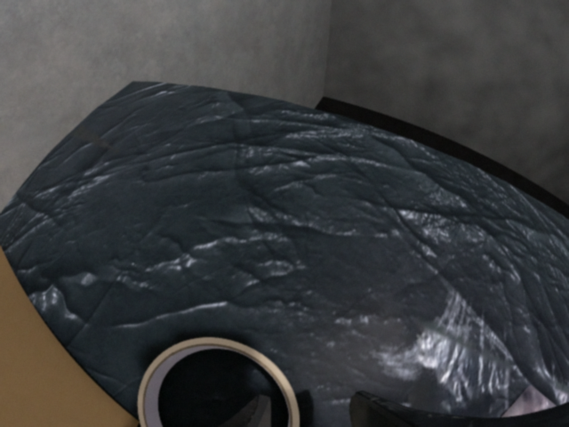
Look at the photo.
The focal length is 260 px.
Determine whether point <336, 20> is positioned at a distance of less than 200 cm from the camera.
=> yes
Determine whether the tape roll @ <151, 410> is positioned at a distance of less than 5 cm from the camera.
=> no
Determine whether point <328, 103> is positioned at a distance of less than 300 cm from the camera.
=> yes
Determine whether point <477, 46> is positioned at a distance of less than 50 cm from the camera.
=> no
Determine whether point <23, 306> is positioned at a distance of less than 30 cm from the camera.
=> yes
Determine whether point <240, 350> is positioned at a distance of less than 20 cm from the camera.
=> yes
